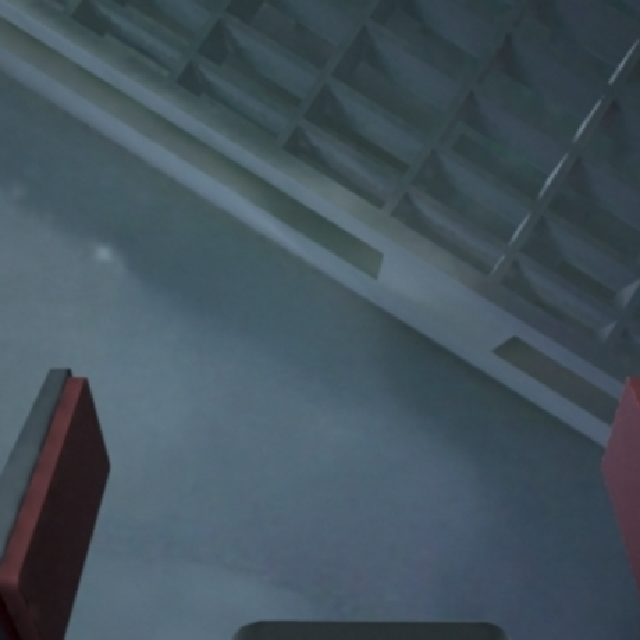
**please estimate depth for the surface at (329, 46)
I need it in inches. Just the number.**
20.7

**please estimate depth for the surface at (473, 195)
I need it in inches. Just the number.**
15.9

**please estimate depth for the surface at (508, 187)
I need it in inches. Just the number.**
14.9

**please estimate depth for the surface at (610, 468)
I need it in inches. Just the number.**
6.0

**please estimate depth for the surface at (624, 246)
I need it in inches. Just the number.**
19.8

